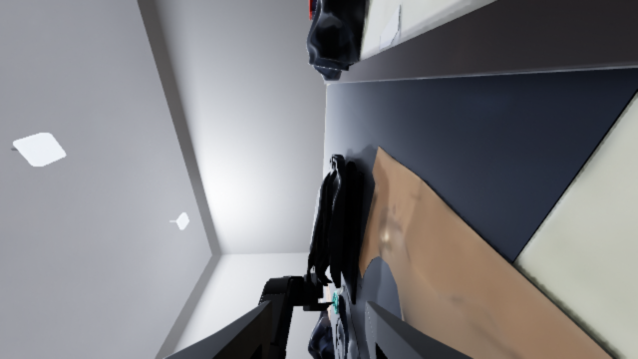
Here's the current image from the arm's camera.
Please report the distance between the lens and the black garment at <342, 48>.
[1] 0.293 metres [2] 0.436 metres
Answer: 2
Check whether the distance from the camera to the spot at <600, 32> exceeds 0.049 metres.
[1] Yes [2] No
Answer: 1
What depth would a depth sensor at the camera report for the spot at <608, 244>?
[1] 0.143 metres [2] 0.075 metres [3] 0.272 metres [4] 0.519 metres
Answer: 2
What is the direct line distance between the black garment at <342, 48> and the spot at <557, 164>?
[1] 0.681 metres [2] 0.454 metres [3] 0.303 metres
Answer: 2
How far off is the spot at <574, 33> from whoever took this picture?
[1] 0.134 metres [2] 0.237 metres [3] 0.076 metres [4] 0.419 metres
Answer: 3
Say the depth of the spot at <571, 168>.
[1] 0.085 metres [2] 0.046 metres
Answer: 1
